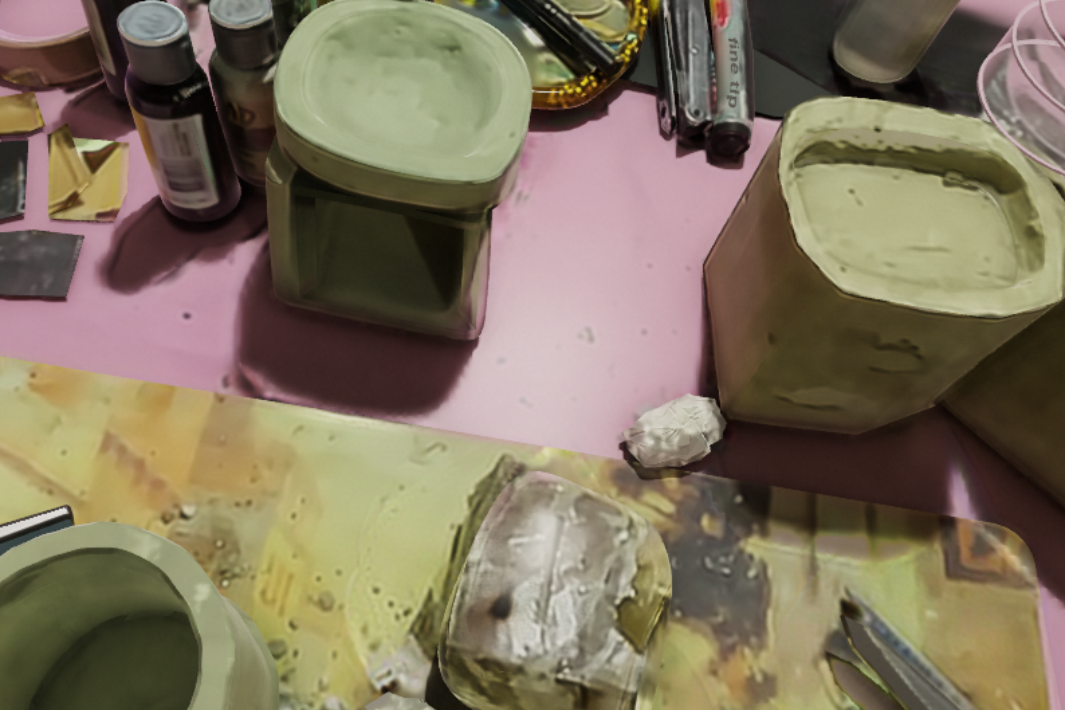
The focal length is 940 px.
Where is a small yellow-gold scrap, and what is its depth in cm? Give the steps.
Position in the image: (93, 184)
Edge pixels: (48, 172), (128, 172)
Size in pixels = 128 − 48 = 80 px
True size ≈ 3.1 cm
Depth = focal length × true size ÷ size in pixels = 940 × 3.1 ÷ 80 = 36.4 cm
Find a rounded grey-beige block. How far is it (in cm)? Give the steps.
Position in the image: (581, 588)
Edge pixels: (461, 571), (662, 657)
Size in pixels = √((662 − 461)² + (657 − 571)²) = 219 px
True size ≈ 6.7 cm
Depth = focal length × true size ÷ size in pixels = 940 × 6.7 ÷ 219 = 28.8 cm
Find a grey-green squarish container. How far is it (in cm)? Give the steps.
Position in the image: (396, 234)
Edge pixels: (357, 320), (421, 0)
Size in pixels = √((421 − 357)² + (320 − 0)²) = 326 px
True size ≈ 11.8 cm
Depth = focal length × true size ÷ size in pixels = 940 × 11.8 ÷ 326 = 34.0 cm
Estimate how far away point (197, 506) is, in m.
0.308
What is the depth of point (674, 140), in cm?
41.6
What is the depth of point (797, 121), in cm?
30.4
